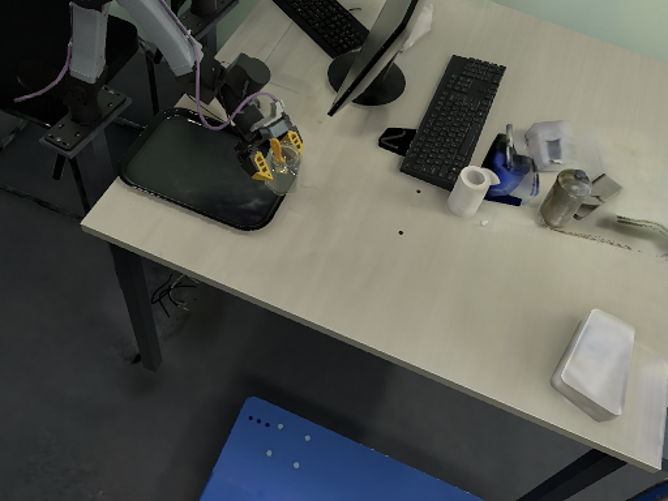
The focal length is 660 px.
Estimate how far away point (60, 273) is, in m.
2.076
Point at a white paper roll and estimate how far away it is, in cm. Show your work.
Location: (476, 184)
Opposite edges: (451, 212), (487, 168)
Apparent size = sqrt((487 - 451)^2 + (212 - 168)^2) = 57 px
Real size ≈ 12.2 cm
Distance = focal length * real size / apparent size = 660 * 12.2 / 57 = 141.3 cm
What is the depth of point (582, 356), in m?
1.242
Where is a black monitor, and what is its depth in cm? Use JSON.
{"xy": [355, 76], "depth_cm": 137.9}
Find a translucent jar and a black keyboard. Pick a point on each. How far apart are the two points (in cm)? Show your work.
Translucent jar: pixel (288, 174), depth ≈ 130.0 cm
Black keyboard: pixel (469, 90), depth ≈ 166.3 cm
Offset across the image ≈ 49.7 cm
Depth offset = 166.3 - 130.0 = 36.3 cm
Straight-line distance = sqrt(offset across the image^2 + depth offset^2) = sqrt(49.7^2 + 36.3^2) = 61.5 cm
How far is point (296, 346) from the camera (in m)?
2.039
